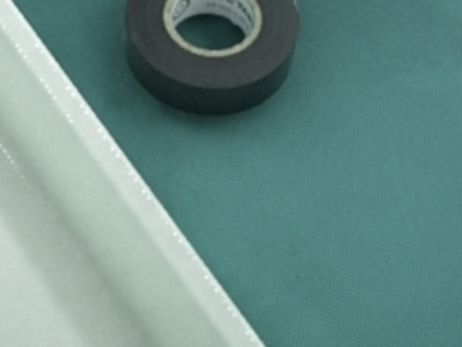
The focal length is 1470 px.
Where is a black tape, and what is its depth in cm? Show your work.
Pixel: (214, 83)
Opposite edges: (123, 33), (298, 33)
Size in the image = 298 - 123 = 175 px
True size ≈ 6.6 cm
Depth = focal length × true size / size in the image = 1470 × 6.6 / 175 = 55.4 cm
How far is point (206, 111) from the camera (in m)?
0.55
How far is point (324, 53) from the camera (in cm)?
57.8
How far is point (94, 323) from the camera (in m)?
0.50
